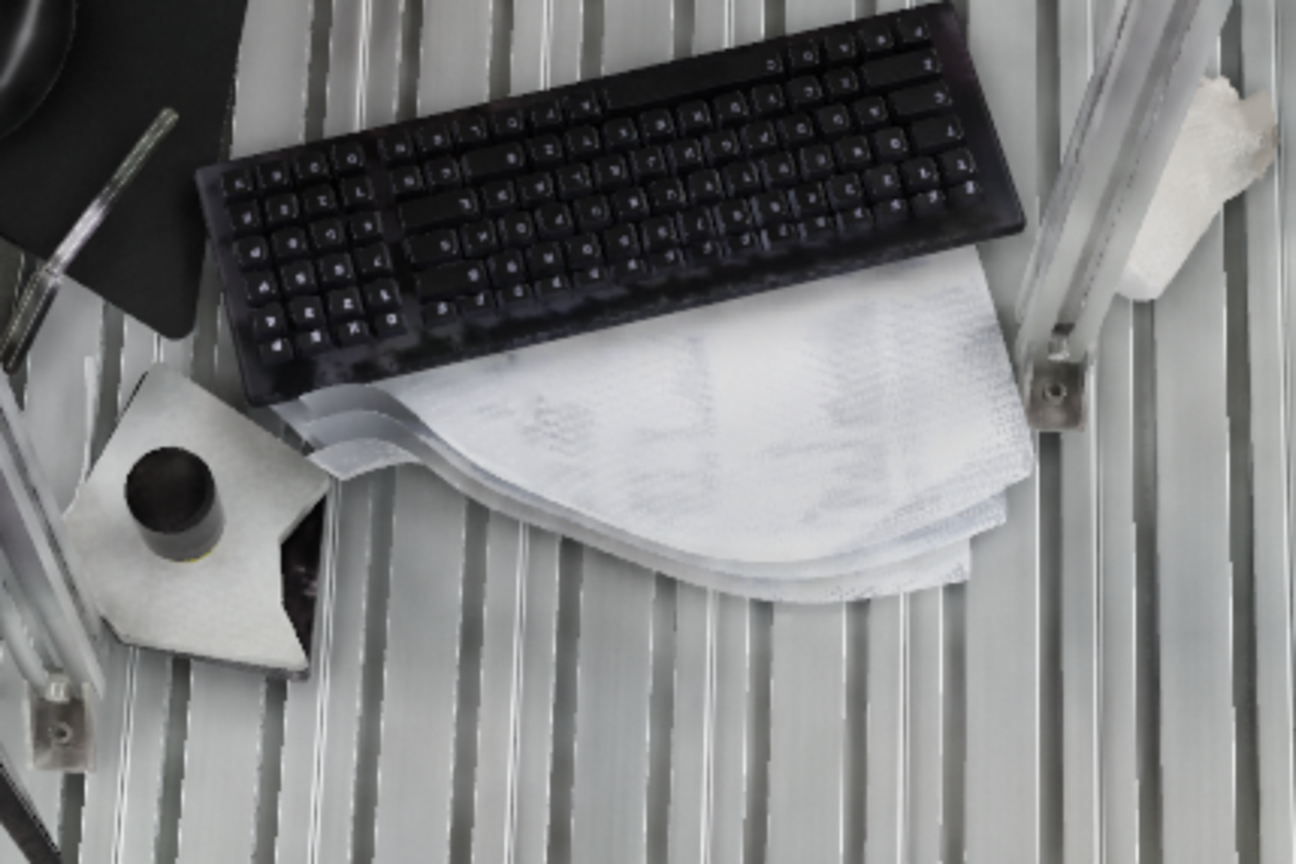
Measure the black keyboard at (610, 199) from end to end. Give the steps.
Real span ≈ 33.9 cm
Edges: (220, 289), (990, 113)
Span in the image = sqrt((990 - 220)^2 + (289 - 113)^2) = 790 px
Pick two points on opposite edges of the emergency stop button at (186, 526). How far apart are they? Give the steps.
Real span ≈ 10.7 cm
Edges: (91, 476), (320, 598)
Span in the image = sqrt((320 - 91)^2 + (598 - 476)^2) = 259 px
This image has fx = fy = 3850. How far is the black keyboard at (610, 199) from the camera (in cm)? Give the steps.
Distance = focal length * real span / span in the image = 3850 * 33.9 / 790 = 165.2 cm
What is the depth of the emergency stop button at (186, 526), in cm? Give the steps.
Distance = focal length * real span / span in the image = 3850 * 10.7 / 259 = 159.1 cm
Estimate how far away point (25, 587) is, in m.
1.466
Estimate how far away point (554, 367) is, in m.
1.632
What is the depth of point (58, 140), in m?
1.674
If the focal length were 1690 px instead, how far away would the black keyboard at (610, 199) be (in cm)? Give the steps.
Distance = focal length * real span / span in the image = 1690 * 33.9 / 790 = 72.5 cm
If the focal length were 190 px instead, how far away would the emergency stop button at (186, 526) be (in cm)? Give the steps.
Distance = focal length * real span / span in the image = 190 * 10.7 / 259 = 7.8 cm
